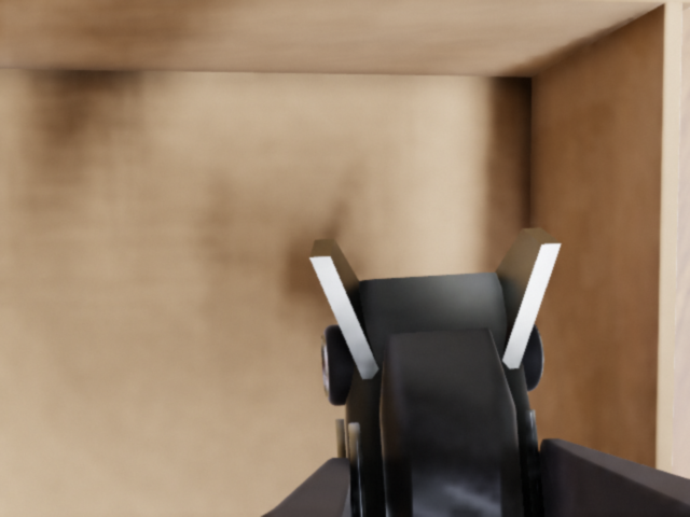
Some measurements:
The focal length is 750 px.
what is distance of the black toy car near (408, 401) to the camera
In millimetres, please. Answer: around 97 mm
How far into the scene is point (510, 410), counting from the camera (millimetres)? Answer: around 98 mm
distance from the black toy car near (408, 401) to point (510, 410) (millimetres)? Answer: around 14 mm
Give me the range from the camera to point (329, 139). In millimetres, please. Answer: around 177 mm
For this image, determine the depth of point (308, 443). In millimetres, please. Answer: around 180 mm
